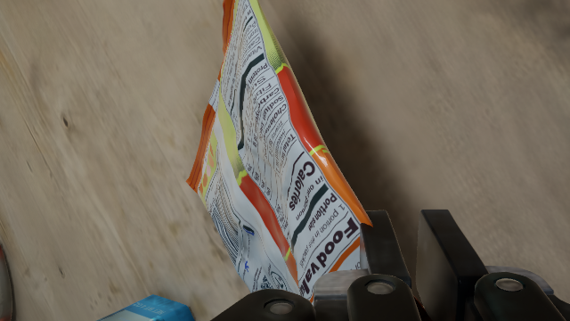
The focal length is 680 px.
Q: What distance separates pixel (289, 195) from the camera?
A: Roughly 7.2 inches
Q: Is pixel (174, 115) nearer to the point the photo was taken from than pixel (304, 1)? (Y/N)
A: N
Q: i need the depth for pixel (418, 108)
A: Roughly 8.7 inches
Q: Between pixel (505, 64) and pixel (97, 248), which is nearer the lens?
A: Pixel (505, 64)
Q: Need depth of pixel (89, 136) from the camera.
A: Roughly 14.2 inches
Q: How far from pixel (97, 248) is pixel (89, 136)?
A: Roughly 2.6 inches
